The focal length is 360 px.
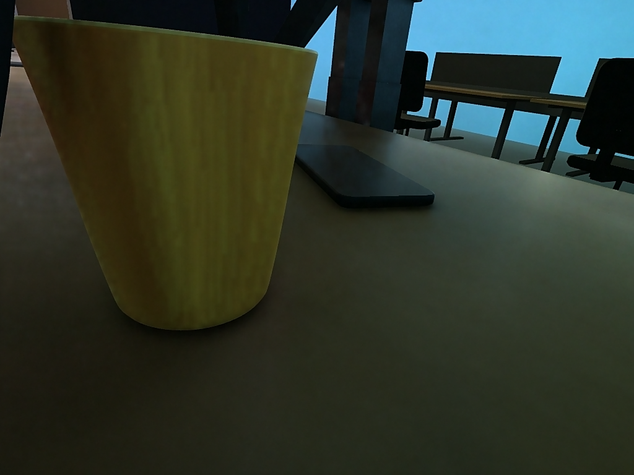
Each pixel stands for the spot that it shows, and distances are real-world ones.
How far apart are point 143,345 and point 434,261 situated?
0.424 ft

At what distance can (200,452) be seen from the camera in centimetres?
8.0

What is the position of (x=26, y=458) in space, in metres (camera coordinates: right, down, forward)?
(-0.061, 0.047, 0.076)

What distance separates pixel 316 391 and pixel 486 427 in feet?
0.15

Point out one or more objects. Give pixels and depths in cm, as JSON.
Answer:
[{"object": "yellow plastic cup", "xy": [167, 198], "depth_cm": 8.6}, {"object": "phone", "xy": [371, 182], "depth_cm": 26.0}]

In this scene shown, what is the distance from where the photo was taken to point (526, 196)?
11.48 inches

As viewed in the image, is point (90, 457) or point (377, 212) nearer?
point (90, 457)

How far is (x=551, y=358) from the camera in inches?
4.69

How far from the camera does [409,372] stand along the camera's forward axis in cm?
10.8

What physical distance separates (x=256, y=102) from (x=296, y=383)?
0.243 ft

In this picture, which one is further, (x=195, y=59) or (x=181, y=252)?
(x=181, y=252)

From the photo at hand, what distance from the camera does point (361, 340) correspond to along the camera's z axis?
0.12m

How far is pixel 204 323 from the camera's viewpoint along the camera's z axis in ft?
0.37

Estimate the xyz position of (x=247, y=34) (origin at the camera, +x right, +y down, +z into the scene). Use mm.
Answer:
(-29, -84, 150)

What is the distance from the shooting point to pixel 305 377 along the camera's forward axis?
10.2cm

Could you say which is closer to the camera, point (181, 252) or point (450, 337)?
point (181, 252)

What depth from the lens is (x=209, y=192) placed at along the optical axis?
88mm
